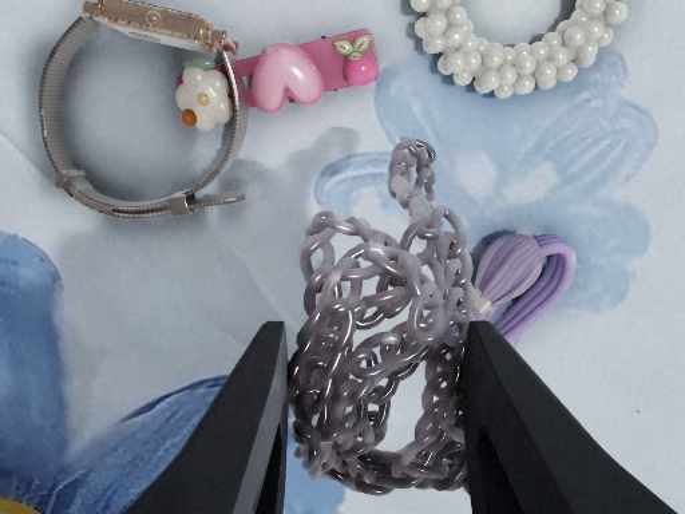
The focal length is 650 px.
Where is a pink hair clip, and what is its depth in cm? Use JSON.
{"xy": [317, 70], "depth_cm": 19.0}
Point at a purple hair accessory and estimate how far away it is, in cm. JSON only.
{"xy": [513, 256], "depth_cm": 20.2}
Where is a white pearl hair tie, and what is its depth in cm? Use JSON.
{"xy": [468, 60], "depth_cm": 18.1}
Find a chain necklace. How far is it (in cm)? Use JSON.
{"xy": [388, 470], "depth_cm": 11.5}
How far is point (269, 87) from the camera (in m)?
0.19
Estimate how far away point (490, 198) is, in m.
0.21
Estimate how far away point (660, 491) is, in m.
0.25
